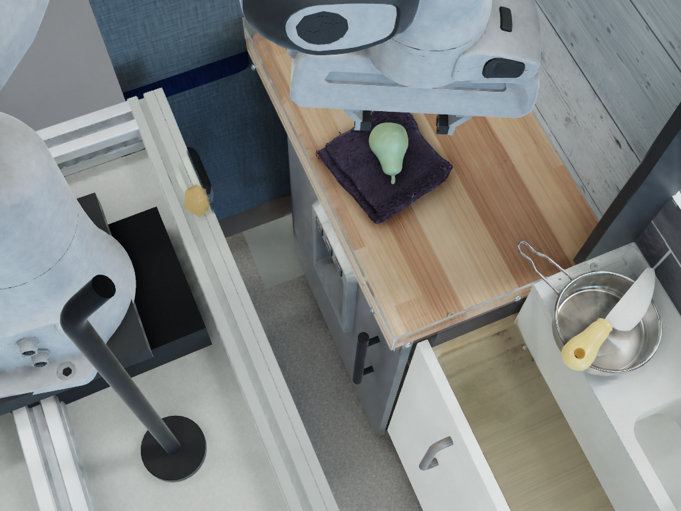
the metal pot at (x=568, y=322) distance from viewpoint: 76.2 centimetres
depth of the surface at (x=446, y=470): 93.7 centimetres
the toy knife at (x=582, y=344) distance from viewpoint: 70.4 centimetres
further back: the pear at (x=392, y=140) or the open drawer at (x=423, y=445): the open drawer
